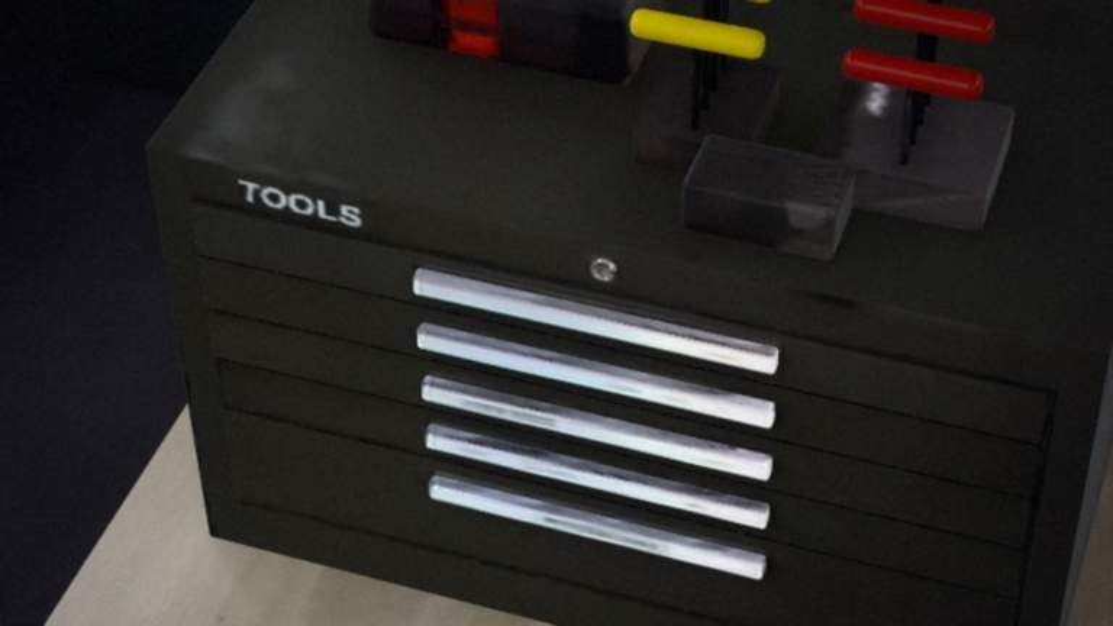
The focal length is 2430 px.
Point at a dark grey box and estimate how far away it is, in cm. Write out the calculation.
Location: (822, 196)
Edge pixels: (685, 180), (850, 214)
Span in the image = √((850 - 685)² + (214 - 180)²) = 168 px
Actual span ≈ 11.5 cm
Depth = focal length · actual span / span in the image = 2430 · 11.5 / 168 = 166.3 cm
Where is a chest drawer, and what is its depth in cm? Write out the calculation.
Location: (673, 433)
Edge pixels: (210, 334), (1028, 522)
Span in the image = √((1028 - 210)² + (522 - 334)²) = 839 px
Actual span ≈ 62.2 cm
Depth = focal length · actual span / span in the image = 2430 · 62.2 / 839 = 180.2 cm
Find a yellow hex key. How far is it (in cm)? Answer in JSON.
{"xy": [649, 25], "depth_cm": 163.7}
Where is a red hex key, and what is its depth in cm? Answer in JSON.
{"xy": [912, 80], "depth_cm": 159.2}
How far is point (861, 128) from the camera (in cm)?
168.0
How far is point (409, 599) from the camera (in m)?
1.958
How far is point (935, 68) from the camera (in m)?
1.589
